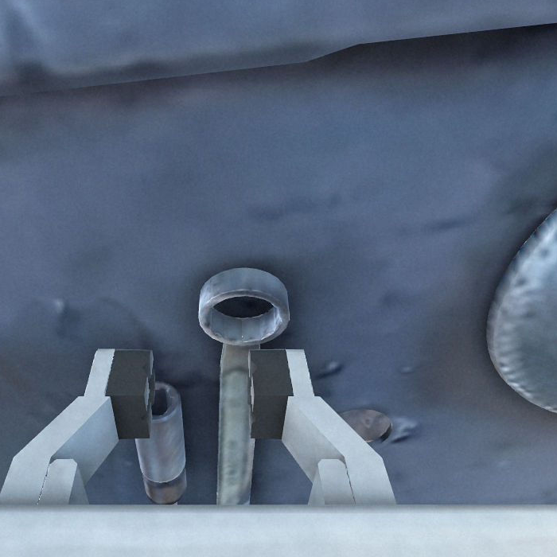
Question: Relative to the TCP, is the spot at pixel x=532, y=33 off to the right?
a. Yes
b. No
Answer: a

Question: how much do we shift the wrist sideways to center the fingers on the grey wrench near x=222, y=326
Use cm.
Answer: 0.6 cm right

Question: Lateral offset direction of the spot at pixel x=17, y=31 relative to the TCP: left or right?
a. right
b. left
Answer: b

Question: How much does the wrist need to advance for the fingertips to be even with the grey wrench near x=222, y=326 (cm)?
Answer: 0.6 cm

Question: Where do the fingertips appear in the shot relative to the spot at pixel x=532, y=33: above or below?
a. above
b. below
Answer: b

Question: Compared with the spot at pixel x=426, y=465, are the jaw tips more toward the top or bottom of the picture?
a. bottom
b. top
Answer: b

